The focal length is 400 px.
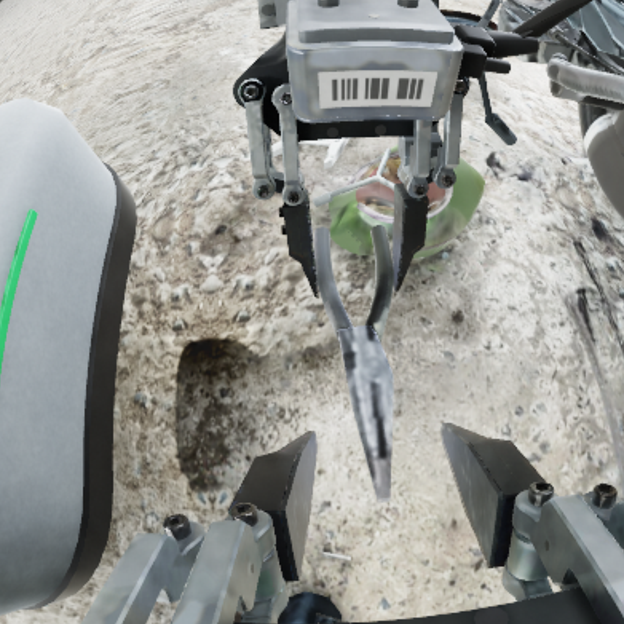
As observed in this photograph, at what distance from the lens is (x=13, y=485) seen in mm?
223

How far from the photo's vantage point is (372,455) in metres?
0.150

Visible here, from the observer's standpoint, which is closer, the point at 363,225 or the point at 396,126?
the point at 396,126

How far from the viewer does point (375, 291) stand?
202mm

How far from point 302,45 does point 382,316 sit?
0.438 feet

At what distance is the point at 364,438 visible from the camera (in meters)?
0.154

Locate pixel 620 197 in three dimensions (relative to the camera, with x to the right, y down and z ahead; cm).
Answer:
(38.6, -17.0, 39.5)

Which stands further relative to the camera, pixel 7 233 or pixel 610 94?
pixel 7 233

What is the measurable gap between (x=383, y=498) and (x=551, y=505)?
4.03 inches

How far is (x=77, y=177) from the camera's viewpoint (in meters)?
0.349

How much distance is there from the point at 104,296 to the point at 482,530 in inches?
16.19

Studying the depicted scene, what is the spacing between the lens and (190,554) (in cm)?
5.9

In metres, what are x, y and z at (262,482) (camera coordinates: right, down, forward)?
(-0.012, 0.038, 0.084)

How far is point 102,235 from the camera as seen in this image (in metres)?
0.395

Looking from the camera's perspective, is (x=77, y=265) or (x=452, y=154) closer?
(x=452, y=154)

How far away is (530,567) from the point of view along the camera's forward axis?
5.6cm

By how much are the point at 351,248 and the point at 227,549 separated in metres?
0.421
